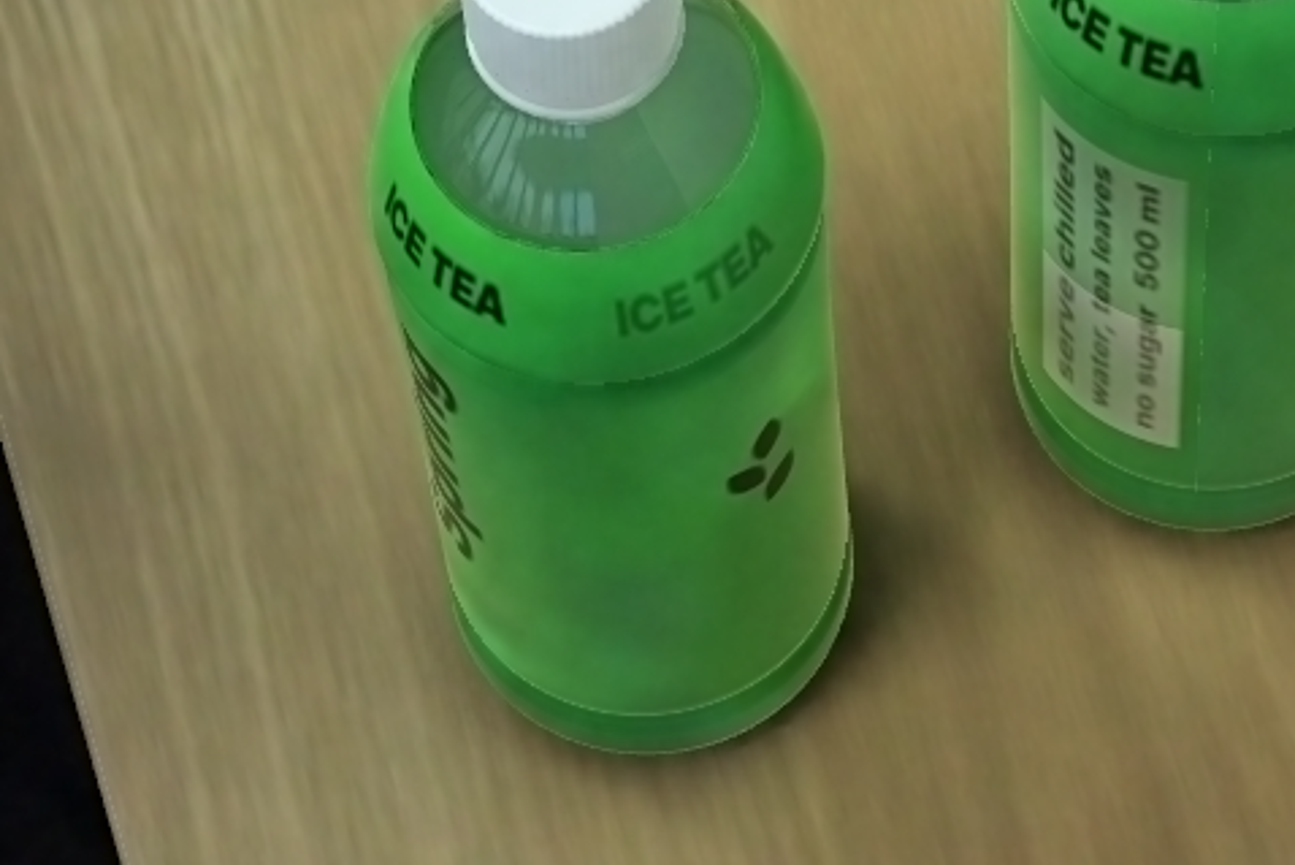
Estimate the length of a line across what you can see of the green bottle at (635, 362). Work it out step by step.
Actual size ≈ 6.4 cm
Edges: (412, 393), (833, 336)
Size in pixels = √((833 − 412)² + (393 − 336)²) = 425 px
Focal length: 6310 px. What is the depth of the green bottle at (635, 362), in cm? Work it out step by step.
Distance = focal length × actual size ÷ size in pixels = 6310 × 6.4 ÷ 425 = 95.0 cm
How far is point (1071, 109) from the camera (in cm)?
93.7
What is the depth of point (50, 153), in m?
1.089
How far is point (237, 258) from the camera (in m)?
1.079
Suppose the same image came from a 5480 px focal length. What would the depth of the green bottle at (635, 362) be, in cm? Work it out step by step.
Distance = focal length × actual size ÷ size in pixels = 5480 × 6.4 ÷ 425 = 82.5 cm
